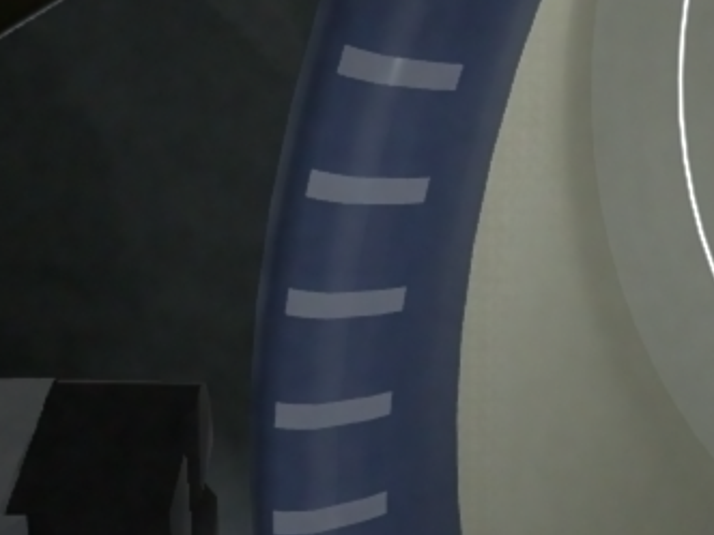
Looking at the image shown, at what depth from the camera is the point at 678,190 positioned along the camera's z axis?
324 millimetres

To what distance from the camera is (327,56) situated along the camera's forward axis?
0.173 metres

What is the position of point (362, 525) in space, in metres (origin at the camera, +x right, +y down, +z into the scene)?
(0.001, 0.026, 0.198)

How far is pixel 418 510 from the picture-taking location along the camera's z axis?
20.4cm

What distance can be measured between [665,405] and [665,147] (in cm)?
4.6

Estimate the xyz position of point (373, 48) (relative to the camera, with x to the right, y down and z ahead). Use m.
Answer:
(0.001, -0.019, 0.171)

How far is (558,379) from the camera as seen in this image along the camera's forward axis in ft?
0.932

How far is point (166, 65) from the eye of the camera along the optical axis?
31.2cm

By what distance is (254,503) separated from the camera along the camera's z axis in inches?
7.77

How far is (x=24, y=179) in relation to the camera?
320 millimetres

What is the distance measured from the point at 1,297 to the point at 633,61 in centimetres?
11.3

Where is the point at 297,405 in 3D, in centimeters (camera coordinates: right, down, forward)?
(-0.6, 1.3, 18.7)

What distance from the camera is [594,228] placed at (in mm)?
315

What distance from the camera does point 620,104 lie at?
0.312m

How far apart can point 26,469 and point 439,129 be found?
0.241 ft
